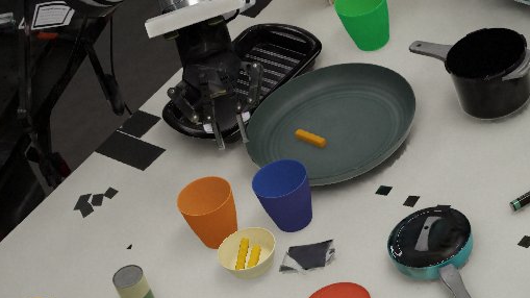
- Tell me the actual length of the blue cup at column 289, row 176. A rough figure will do.
- 0.1 metres.
- I need the actual distance from the black saucepan at column 483, row 69 to the blue cup at column 289, row 176, not the on-screen one. A rough figure will do.
- 0.3 metres.
- Confirm or deny: the blue cup at column 289, row 176 is wider than 0.028 metres.
- Yep.
- What's the depth to the blue cup at column 289, row 176? A rough figure will do.
- 3.2 metres.
